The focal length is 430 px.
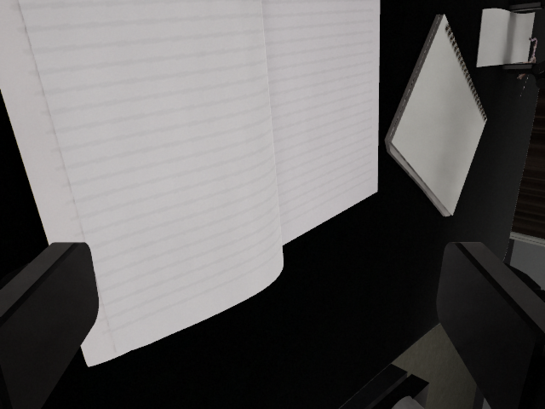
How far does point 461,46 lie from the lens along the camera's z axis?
1.614 feet

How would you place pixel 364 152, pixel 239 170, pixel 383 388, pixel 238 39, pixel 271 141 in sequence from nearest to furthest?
pixel 238 39
pixel 239 170
pixel 271 141
pixel 364 152
pixel 383 388

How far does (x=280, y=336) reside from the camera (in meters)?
0.36

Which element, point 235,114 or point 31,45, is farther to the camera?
point 235,114

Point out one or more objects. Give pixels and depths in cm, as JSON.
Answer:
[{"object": "white spiral notebook", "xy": [436, 112], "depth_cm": 45.9}, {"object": "white bookmark", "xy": [499, 39], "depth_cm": 56.2}]

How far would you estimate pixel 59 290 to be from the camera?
88 mm

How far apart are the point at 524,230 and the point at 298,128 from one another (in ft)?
3.98

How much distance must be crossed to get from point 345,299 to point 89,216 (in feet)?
0.94

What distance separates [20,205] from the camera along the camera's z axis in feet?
0.63

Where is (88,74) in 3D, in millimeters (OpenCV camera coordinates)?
(-78, -55, 183)

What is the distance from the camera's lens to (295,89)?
30.2 cm

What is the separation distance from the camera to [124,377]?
25.2cm

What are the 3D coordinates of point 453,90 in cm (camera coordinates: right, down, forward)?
(20.2, -12.7, 48.0)

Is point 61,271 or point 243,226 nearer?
point 61,271

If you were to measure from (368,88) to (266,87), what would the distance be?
0.15 metres

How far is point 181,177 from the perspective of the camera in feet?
0.72

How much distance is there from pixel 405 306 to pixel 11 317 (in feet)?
1.71

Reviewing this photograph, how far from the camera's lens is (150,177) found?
211 mm
